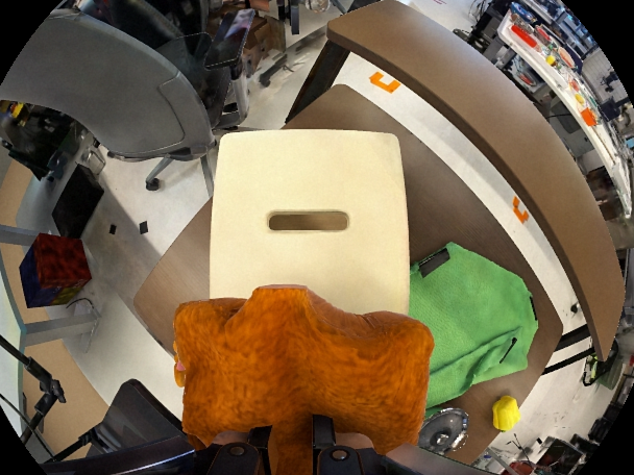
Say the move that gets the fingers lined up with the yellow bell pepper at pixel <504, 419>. Right: 31 cm / down: 18 cm.
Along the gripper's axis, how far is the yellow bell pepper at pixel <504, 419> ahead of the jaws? About 15 cm.
